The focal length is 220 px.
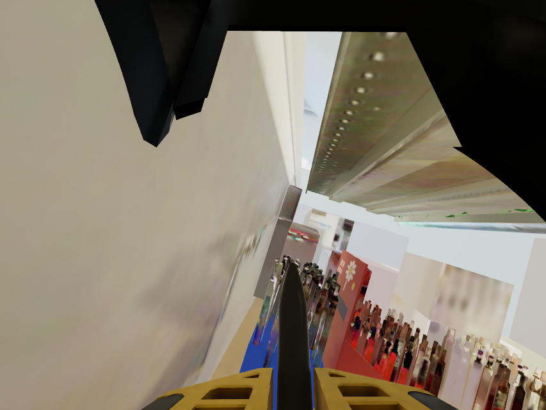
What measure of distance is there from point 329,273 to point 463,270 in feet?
0.785

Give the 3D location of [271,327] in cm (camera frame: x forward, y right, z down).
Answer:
(30.2, 0.0, 16.6)

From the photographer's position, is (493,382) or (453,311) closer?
(493,382)

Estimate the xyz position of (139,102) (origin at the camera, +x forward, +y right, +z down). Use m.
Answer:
(0.015, -0.009, -0.007)

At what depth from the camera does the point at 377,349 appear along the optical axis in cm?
31.7

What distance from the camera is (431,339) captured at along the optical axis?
13.99 inches

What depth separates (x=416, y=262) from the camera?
0.448 metres

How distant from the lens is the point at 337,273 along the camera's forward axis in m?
0.331

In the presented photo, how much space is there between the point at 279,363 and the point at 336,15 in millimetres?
90

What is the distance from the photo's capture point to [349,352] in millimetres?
274

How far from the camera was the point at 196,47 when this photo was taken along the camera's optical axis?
0.019m

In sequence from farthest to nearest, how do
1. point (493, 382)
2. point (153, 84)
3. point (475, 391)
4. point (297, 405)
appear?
point (475, 391) → point (493, 382) → point (297, 405) → point (153, 84)

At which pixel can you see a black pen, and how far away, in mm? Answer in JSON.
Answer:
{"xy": [297, 373], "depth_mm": 70}

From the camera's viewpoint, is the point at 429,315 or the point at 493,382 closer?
the point at 493,382

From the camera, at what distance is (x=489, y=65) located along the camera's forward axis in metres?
0.016

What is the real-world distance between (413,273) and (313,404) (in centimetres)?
33.5

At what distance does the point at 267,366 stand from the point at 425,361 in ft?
0.656

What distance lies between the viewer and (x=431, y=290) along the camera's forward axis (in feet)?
1.236
